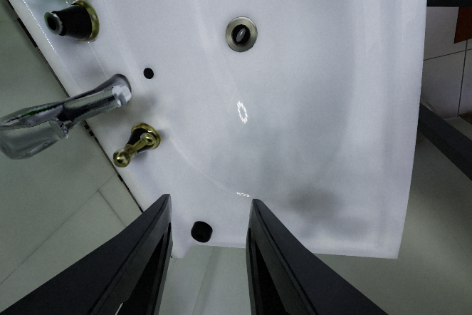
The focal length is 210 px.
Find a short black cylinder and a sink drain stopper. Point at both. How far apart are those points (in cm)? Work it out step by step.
Short black cylinder: pixel (202, 229), depth ≈ 50.6 cm
Sink drain stopper: pixel (240, 28), depth ≈ 41.5 cm
Difference in the image plane ≈ 43.6 cm
Depth difference = 50.6 - 41.5 = 9.1 cm
Total distance = √(difference in the image plane² + depth difference²) = √(43.6² + 9.1²) = 44.5 cm
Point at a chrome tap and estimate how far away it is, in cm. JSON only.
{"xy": [55, 125], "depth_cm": 18.0}
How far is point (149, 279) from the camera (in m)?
0.077
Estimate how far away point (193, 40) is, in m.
0.432
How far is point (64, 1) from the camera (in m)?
0.346
